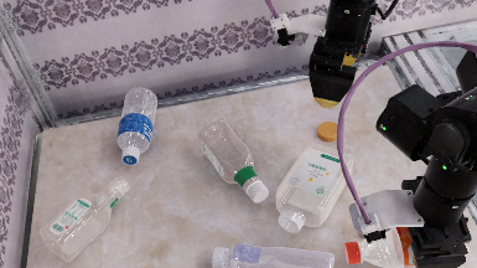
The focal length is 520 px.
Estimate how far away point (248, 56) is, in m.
1.084
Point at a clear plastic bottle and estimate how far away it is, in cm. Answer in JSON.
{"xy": [134, 130], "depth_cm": 92.8}
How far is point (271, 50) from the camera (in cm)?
107.9
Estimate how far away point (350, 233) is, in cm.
80.4
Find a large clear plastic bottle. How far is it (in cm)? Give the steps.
Position in the image: (307, 184)
Opposite edges: (288, 170), (338, 198)
Size in the image = sqrt((338 - 288)^2 + (198 - 170)^2) = 57 px
Actual size ≈ 8.8 cm
Distance from the camera = focal length * actual size / size in the image = 520 * 8.8 / 57 = 80.3 cm
